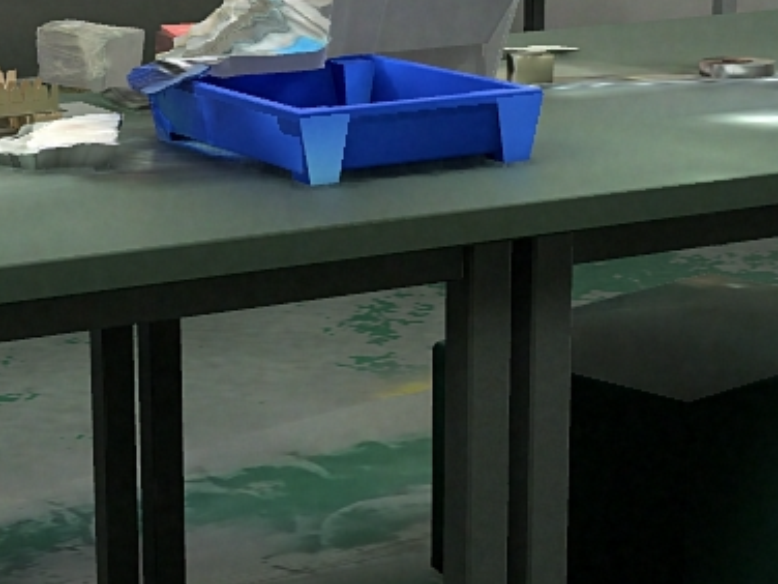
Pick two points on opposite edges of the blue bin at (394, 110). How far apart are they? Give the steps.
Real size ~ 35.7 cm
Opposite edges: (155, 123), (539, 115)
Size in the image = sqrt((539 - 155)**2 + (123 - 115)**2) = 384 px
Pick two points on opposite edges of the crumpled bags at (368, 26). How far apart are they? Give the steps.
Real size ~ 32.3 cm
Opposite edges: (192, 26), (510, 26)
Size in the image = 510 - 192 = 318 px
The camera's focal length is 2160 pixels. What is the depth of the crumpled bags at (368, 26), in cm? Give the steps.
Depth = focal length * real size / size in the image = 2160 * 32.3 / 318 = 219.4 cm
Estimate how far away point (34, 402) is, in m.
3.845
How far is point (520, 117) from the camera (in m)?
1.847
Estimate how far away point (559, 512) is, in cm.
180.6
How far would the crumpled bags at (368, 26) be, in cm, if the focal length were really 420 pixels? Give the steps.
Depth = focal length * real size / size in the image = 420 * 32.3 / 318 = 42.7 cm
